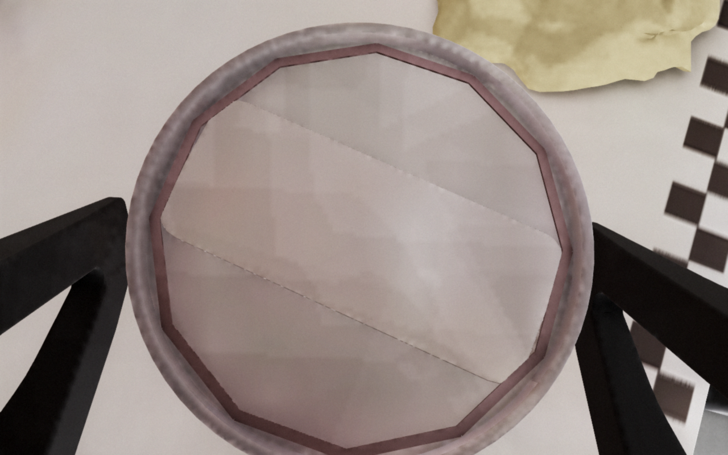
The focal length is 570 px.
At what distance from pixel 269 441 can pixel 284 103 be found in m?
0.047

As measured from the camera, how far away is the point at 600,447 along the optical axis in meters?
0.101

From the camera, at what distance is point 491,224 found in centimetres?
8.1

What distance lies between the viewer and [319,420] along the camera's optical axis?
0.074m

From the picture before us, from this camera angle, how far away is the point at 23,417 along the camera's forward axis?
0.091m

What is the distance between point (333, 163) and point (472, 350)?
0.107 feet

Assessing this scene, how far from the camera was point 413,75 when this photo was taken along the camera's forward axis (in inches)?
3.37

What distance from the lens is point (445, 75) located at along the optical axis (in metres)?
0.086

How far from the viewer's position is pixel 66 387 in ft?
0.308

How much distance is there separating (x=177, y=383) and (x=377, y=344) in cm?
2.6

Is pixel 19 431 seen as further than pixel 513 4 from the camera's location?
No

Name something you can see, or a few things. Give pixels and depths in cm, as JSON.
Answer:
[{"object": "pale pink can", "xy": [160, 257], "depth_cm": 7.8}]

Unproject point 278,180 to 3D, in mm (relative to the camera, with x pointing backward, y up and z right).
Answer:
(-81, 7, -12)

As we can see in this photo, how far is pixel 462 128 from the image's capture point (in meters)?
0.084

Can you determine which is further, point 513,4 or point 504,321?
point 513,4

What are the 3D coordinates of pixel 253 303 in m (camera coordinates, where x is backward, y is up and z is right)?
(-0.077, -0.010, -0.015)
